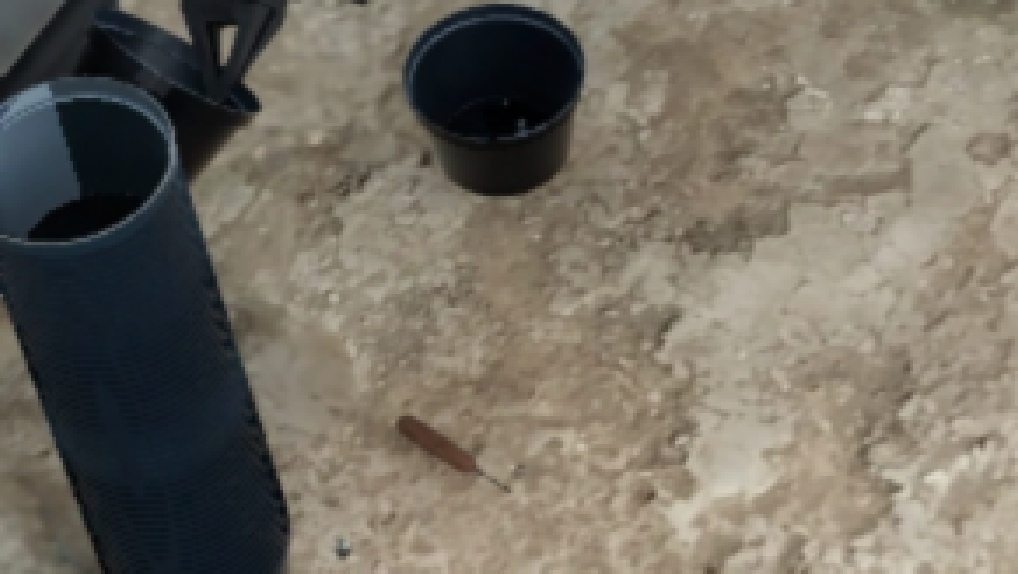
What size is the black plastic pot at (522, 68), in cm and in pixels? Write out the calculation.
Physical size ≈ 15.7 cm
Edge pixels: (493, 4), (493, 195)
Size in the image = 195 - 4 = 191 px
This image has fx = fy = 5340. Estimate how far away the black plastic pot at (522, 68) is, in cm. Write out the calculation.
Distance = focal length × physical size / size in the image = 5340 × 15.7 / 191 = 438.9 cm
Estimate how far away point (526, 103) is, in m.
4.361
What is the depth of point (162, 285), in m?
3.648
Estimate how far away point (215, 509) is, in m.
3.824
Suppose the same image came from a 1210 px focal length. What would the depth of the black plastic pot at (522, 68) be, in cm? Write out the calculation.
Distance = focal length × physical size / size in the image = 1210 × 15.7 / 191 = 99.5 cm
